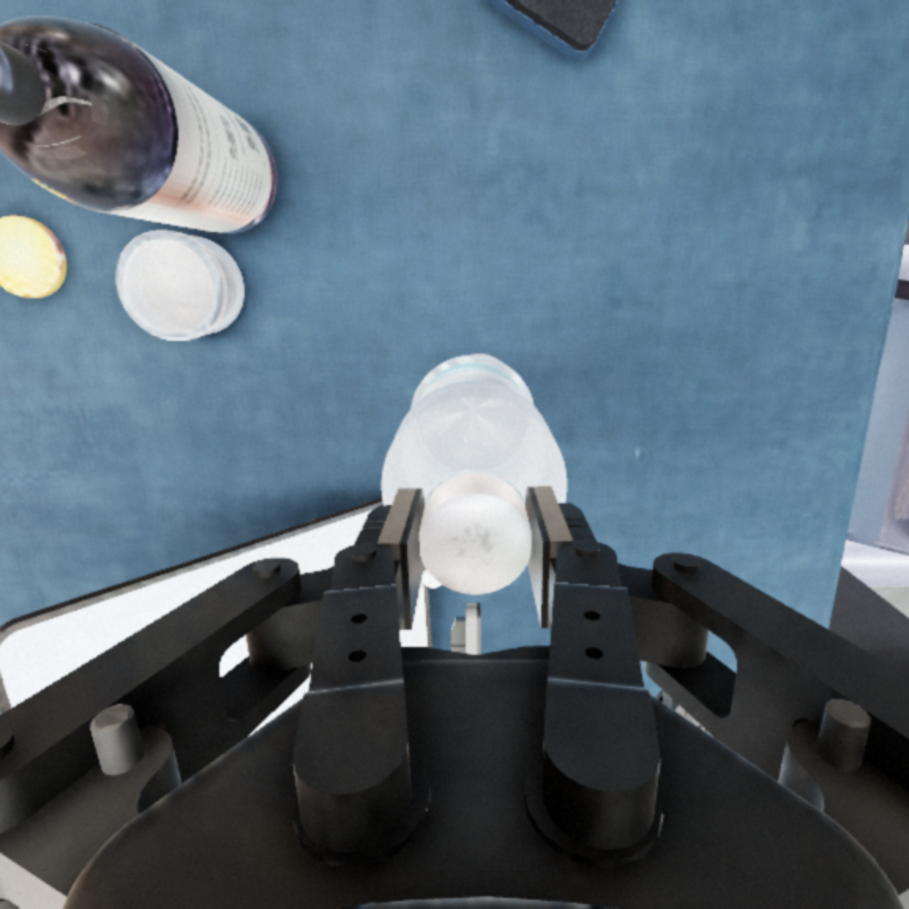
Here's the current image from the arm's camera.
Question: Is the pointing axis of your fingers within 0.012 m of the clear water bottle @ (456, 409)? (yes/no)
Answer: No.

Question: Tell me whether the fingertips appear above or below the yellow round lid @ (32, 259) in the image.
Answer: The fingertips appear below the yellow round lid @ (32, 259) in the image.

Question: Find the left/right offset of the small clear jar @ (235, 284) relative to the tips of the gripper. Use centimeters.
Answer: Roughly 14.6 cm left for the small clear jar @ (235, 284).

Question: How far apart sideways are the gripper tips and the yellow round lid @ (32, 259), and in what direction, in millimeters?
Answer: From here, 274 mm left.

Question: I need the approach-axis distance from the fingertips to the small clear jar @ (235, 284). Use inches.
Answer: Something like 8.6 in.

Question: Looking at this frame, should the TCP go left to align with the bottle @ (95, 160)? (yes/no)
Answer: Yes.

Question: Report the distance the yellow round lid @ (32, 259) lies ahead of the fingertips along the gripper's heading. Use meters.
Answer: The yellow round lid @ (32, 259): 0.224 m.

